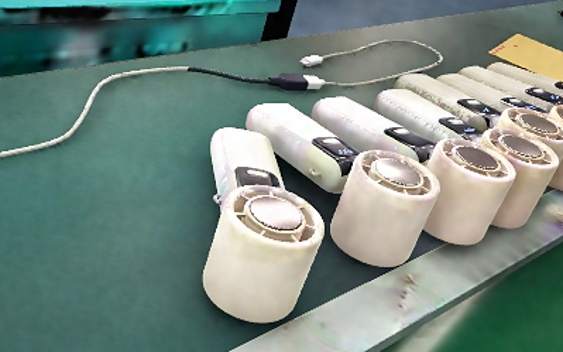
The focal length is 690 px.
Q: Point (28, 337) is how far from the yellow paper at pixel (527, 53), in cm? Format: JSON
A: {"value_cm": 74.1}
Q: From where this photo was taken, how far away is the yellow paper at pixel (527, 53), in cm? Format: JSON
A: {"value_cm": 88.8}
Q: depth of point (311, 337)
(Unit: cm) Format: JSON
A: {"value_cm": 37.8}
